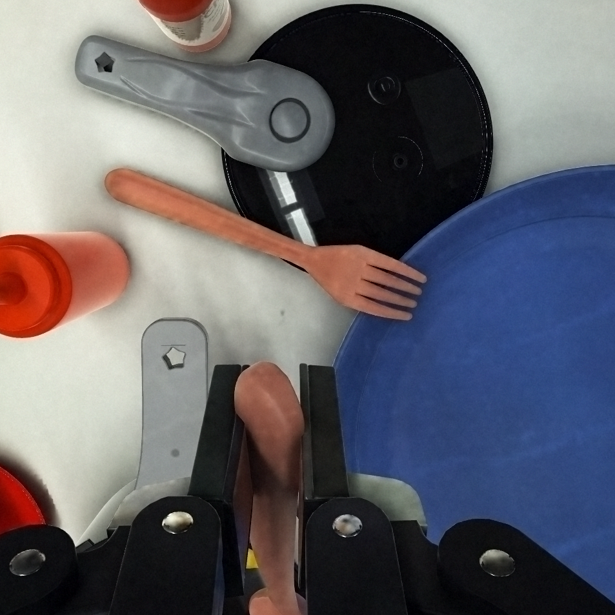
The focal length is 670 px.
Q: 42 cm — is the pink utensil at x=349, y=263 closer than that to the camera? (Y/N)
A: Y
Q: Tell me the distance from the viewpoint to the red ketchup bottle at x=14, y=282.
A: 21.1 cm
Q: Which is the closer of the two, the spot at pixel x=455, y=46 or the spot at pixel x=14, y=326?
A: The spot at pixel x=14, y=326
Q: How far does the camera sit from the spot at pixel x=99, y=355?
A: 31.5 cm
